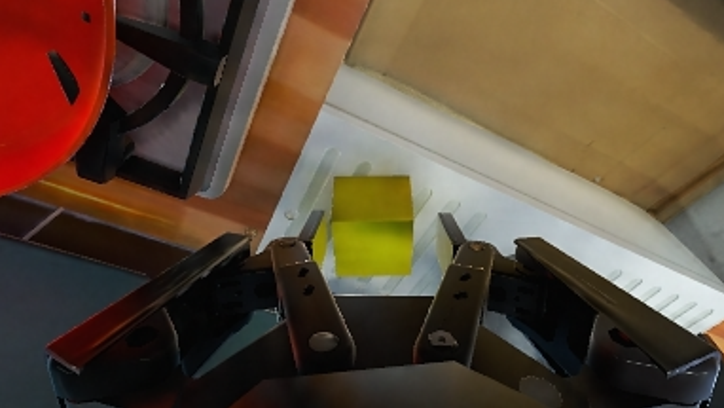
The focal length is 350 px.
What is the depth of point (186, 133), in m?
0.15
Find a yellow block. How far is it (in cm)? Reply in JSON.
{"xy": [376, 213], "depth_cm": 17.1}
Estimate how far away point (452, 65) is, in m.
0.25
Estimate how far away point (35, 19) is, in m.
0.11
